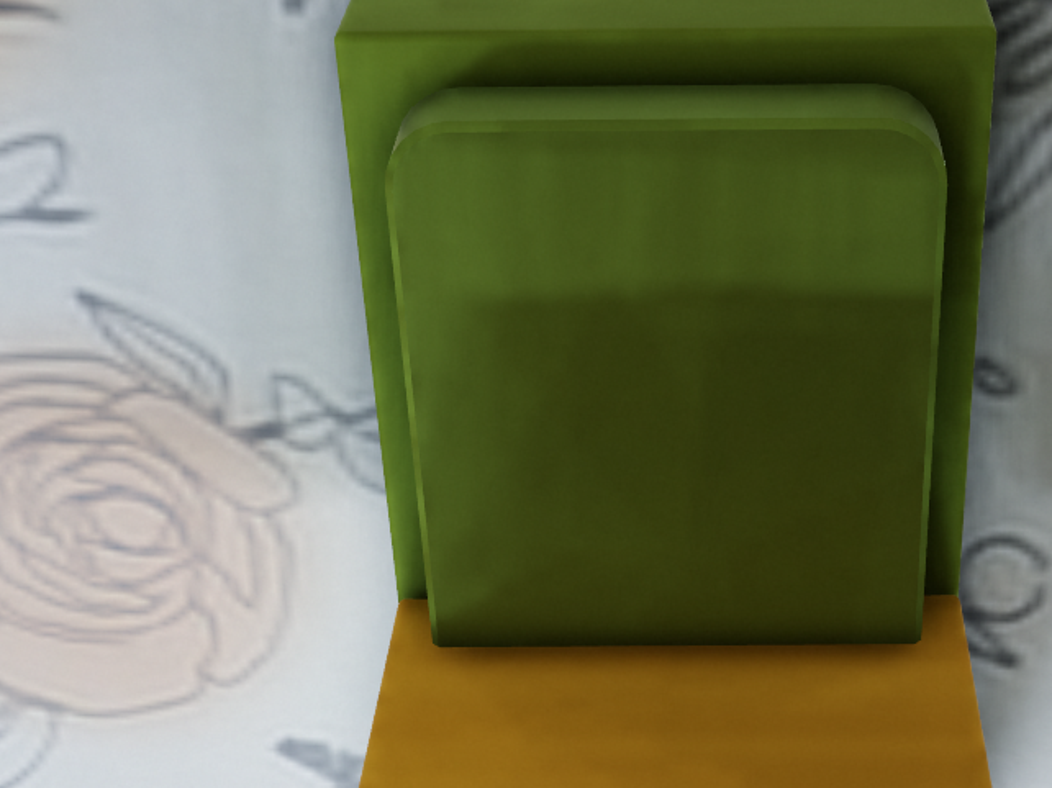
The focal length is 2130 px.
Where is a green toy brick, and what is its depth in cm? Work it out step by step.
Position in the image: (682, 361)
Edges: (365, 310), (978, 305)
Size in the image = sqrt((978 - 365)**2 + (310 - 305)**2) = 613 px
True size ~ 3.1 cm
Distance from the camera = focal length * true size / size in the image = 2130 * 3.1 / 613 = 10.8 cm
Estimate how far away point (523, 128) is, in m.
0.099
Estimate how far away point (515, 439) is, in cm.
10.8
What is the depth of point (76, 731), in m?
0.137
